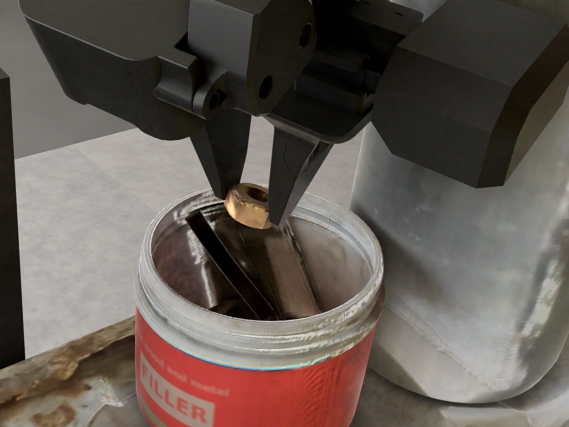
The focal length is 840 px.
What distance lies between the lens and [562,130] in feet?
1.026

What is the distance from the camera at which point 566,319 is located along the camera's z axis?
0.385m

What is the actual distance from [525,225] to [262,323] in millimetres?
113

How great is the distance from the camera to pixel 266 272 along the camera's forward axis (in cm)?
39.4

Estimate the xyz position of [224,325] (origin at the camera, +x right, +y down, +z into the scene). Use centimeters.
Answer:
(-2.2, 4.1, 31.0)

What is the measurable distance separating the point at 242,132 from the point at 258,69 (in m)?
0.131

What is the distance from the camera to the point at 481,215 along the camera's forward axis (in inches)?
13.25

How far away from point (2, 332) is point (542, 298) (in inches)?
12.12

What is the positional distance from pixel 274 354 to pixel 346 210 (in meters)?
0.086

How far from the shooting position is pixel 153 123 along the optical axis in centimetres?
21.2

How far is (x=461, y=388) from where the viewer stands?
0.387m

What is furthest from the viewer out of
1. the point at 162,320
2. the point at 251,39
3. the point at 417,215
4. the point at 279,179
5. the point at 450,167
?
the point at 417,215

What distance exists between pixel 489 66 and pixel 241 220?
0.423 ft

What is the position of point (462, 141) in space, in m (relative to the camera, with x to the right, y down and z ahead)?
(0.047, -0.019, 0.220)

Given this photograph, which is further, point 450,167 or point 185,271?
point 185,271

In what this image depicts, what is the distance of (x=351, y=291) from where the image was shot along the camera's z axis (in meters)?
0.388

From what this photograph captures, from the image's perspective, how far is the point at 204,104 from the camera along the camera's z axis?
19.4cm

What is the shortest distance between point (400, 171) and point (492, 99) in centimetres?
13.6

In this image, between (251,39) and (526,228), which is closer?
(251,39)

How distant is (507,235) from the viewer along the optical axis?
33.9 cm

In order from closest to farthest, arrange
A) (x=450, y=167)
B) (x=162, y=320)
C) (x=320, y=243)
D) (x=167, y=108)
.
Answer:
1. (x=167, y=108)
2. (x=450, y=167)
3. (x=162, y=320)
4. (x=320, y=243)

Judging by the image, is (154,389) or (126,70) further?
(154,389)

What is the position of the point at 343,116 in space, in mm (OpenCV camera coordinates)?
(18, -29, 255)
